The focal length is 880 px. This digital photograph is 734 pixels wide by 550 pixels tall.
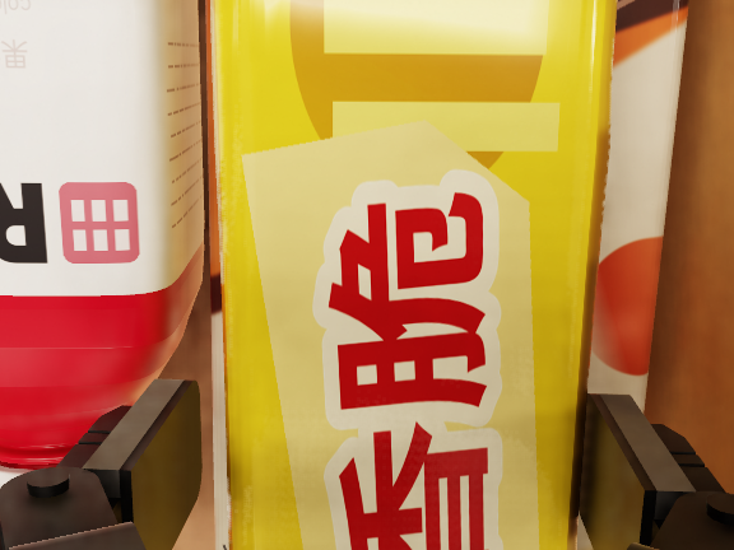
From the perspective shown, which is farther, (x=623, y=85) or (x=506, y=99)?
(x=623, y=85)

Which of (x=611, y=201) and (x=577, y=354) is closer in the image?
(x=577, y=354)

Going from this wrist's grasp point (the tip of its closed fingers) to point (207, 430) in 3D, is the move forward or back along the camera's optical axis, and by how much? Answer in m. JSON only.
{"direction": "forward", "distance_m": 0.073}

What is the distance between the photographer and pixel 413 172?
0.130m

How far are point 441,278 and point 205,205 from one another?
0.306ft

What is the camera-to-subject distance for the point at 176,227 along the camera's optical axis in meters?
0.162

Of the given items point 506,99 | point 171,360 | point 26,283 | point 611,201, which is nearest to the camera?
point 506,99

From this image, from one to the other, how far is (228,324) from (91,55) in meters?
0.050

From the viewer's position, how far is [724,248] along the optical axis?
6.42 inches

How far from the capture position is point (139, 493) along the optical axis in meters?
0.119

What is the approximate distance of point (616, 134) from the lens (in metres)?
0.171

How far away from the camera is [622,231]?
17.5 cm

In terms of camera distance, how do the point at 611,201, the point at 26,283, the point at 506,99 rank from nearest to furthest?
the point at 506,99 → the point at 26,283 → the point at 611,201

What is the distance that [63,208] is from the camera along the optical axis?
0.487ft

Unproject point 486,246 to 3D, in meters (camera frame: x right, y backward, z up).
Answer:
(0.018, -0.133, 0.004)

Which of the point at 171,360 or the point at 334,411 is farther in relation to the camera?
the point at 171,360

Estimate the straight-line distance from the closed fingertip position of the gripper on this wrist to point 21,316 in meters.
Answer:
0.067

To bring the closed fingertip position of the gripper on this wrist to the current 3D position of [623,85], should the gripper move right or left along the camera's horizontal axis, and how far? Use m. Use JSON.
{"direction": "right", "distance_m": 0.045}

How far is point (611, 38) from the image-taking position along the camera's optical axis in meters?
0.129

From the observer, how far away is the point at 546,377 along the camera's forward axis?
0.455 ft

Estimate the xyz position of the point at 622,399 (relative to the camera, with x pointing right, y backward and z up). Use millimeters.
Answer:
(41, -142, -20)

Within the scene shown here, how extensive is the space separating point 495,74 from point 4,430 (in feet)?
0.381

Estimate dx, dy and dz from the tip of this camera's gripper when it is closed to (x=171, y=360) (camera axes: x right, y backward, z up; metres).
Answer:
(-0.053, -0.068, 0.007)

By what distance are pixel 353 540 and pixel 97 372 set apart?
55 mm

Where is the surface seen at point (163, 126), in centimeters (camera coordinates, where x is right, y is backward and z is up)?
(-3.5, -15.2, 2.6)
